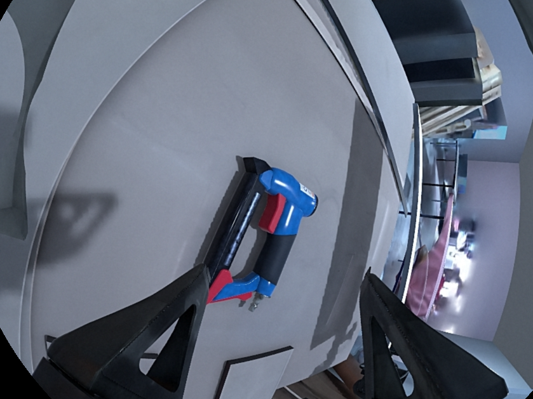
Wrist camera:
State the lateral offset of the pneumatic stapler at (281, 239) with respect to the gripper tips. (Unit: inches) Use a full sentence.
The off-center distance of the pneumatic stapler at (281, 239) from the gripper centerline is 0.8in left.

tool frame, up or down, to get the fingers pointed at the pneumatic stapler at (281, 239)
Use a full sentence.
In the gripper frame, the vertical direction toward the pneumatic stapler at (281, 239) is down.

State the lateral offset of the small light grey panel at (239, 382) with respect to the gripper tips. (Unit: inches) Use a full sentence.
The off-center distance of the small light grey panel at (239, 382) from the gripper centerline is 3.6in left.

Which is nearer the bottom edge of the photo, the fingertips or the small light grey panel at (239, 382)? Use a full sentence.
The small light grey panel at (239, 382) is closer to the bottom edge than the fingertips.

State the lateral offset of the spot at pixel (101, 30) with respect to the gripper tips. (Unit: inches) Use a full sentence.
The off-center distance of the spot at pixel (101, 30) from the gripper centerline is 7.3in left.

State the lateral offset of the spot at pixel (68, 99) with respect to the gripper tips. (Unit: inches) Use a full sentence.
The off-center distance of the spot at pixel (68, 99) from the gripper centerline is 7.7in left.

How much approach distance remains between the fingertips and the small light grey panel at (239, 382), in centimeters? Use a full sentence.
The forward offset of the small light grey panel at (239, 382) from the gripper's fingertips along the gripper's pointing direction is 2.8cm.

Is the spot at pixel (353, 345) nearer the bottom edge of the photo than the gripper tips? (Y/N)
Y.

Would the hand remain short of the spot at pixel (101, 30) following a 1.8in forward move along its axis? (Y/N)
Y

